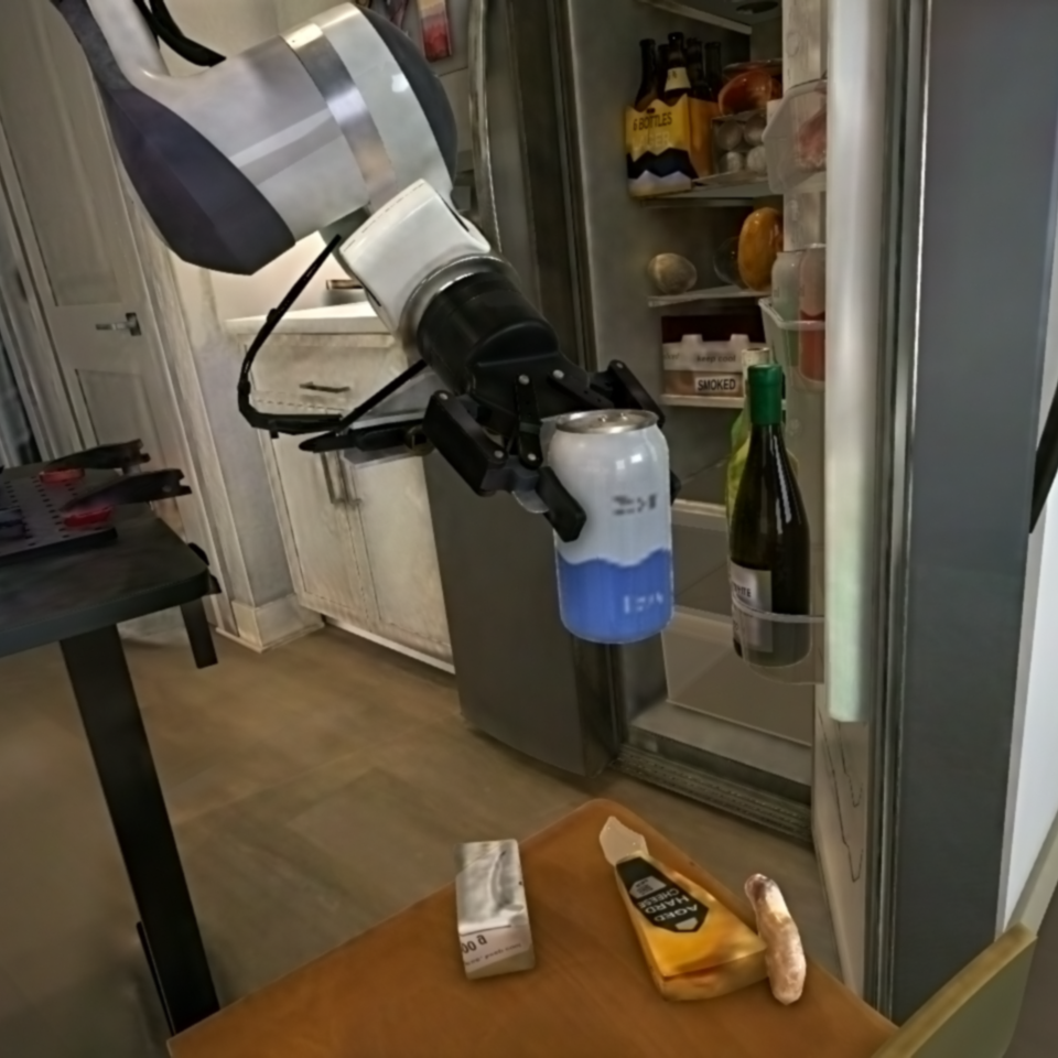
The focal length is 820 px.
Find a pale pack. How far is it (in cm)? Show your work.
Pixel: (489, 882)
Opposite edges: (457, 912), (525, 902)
Size in pixels = sqrt((525 - 457)^2 + (912 - 902)^2) = 69 px
Physical size: about 4.5 cm
Depth = focal length * physical size / size in pixels = 820 * 4.5 / 69 = 53.5 cm
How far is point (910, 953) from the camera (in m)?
0.807
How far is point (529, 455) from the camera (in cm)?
43.1
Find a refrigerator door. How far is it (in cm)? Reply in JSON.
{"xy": [922, 658], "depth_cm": 70.5}
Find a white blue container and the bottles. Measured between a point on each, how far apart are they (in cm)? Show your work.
White blue container: at (615, 477), depth: about 41.4 cm
Bottles: at (673, 88), depth: about 130.4 cm
Offset in the image plane: about 68.8 cm
Depth offset = 130.4 - 41.4 = 89.0 cm
Distance = sqrt(offset in the image plane^2 + depth offset^2) = sqrt(68.8^2 + 89.0^2) = 112.5 cm
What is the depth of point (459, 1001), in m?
0.521
